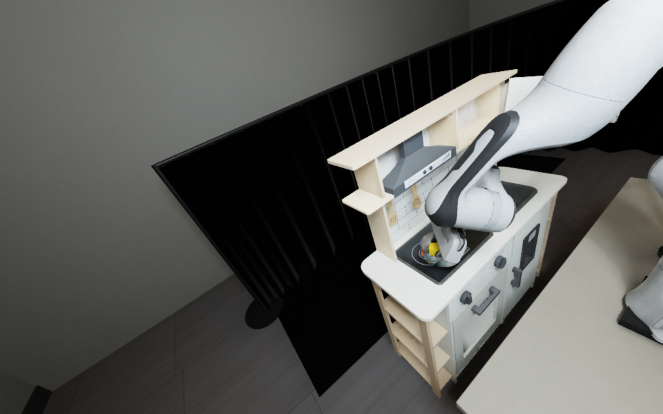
measured depth of the oven door located at [490, 301] - 0.75 m
camera-to-spot at [496, 257] distance - 0.73 m
line length the spot at [316, 254] to the oven door located at [490, 301] - 1.12 m
range the spot at [399, 103] to the spot at [496, 257] - 1.30 m
